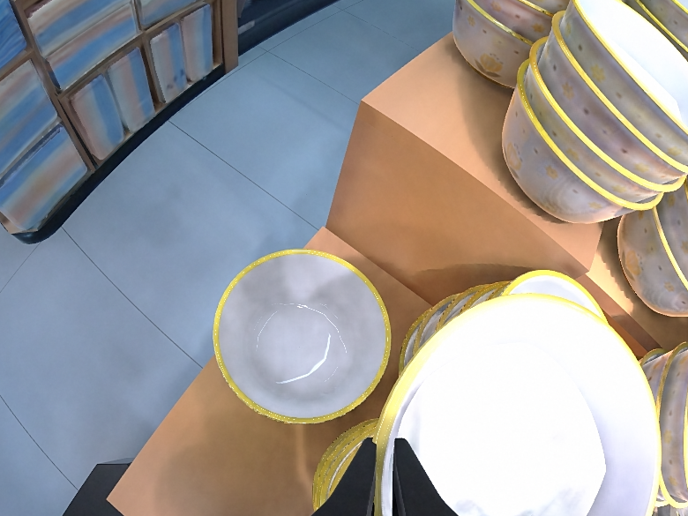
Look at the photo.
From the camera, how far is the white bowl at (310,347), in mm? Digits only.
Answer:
306
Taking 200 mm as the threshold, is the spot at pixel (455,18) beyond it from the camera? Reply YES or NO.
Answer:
YES.
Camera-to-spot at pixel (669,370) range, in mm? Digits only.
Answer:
181
